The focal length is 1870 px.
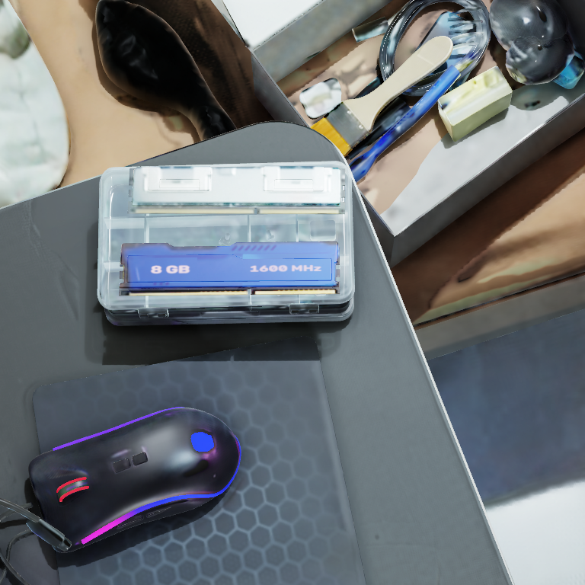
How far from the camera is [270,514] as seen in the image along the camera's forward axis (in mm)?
1133

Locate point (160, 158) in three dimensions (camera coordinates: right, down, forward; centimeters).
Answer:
(-8.6, -8.7, 121.8)

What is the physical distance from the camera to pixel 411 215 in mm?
1552

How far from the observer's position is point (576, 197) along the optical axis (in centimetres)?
156.5

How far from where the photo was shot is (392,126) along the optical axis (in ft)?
5.102

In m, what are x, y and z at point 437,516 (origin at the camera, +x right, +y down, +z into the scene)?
(0.088, 0.136, 1.132)

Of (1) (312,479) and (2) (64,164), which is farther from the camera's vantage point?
(2) (64,164)

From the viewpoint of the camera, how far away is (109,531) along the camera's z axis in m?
1.114

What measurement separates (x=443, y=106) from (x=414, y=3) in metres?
0.098

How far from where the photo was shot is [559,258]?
1.576 m

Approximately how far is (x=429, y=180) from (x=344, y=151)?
7.5 centimetres

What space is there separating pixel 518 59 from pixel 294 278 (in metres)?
0.491

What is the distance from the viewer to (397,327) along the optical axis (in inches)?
46.20

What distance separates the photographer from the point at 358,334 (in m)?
1.173

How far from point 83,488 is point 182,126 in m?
0.532

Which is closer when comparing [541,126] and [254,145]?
[254,145]

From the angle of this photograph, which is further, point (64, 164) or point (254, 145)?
point (64, 164)
